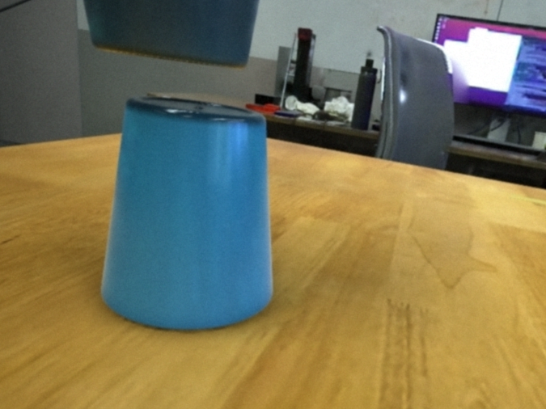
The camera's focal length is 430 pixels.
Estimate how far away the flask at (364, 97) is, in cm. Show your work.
True size ≈ 26.4 cm
Opposite edges: (359, 129), (370, 59)
Size in the image = sqrt((370 - 359)^2 + (129 - 59)^2) = 71 px
Distance = focal length * true size / size in the image = 430 * 26.4 / 71 = 159.9 cm
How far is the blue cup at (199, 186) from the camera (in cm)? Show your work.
True size ≈ 9.5 cm
Opposite edges: (181, 329), (211, 102)
Size in the image = sqrt((211 - 181)^2 + (329 - 102)^2) = 229 px
Distance = focal length * true size / size in the image = 430 * 9.5 / 229 = 17.8 cm
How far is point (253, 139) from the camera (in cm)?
17.0
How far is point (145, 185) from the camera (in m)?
0.16
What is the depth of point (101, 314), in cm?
17.7
